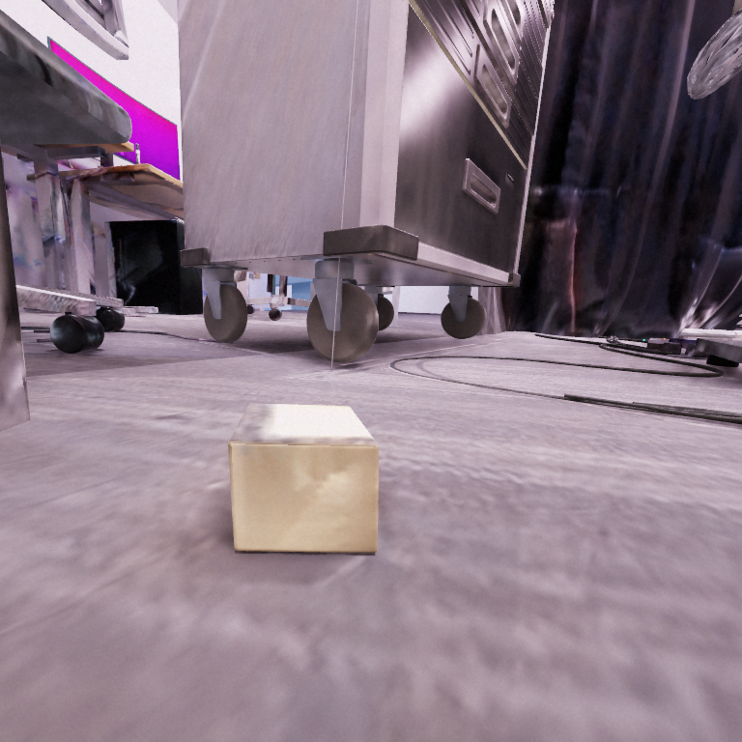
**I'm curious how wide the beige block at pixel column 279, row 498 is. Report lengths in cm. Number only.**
5.5

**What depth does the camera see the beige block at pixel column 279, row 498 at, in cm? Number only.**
13.2

